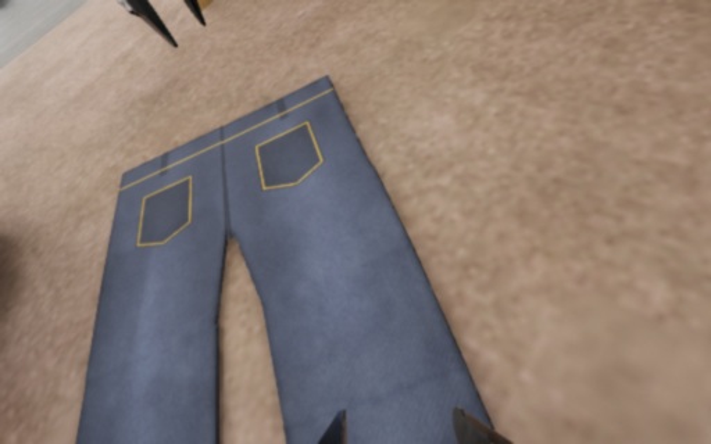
1. In terms of distance from the camera, does the spot at pixel <159, 232> exceed the spot at pixel <185, 18>?
no
2. Give me the range from the camera to the spot at pixel <407, 143>.
approximately 30.2 cm
3. Find the depth of the spot at pixel <178, 64>.
approximately 54.0 cm
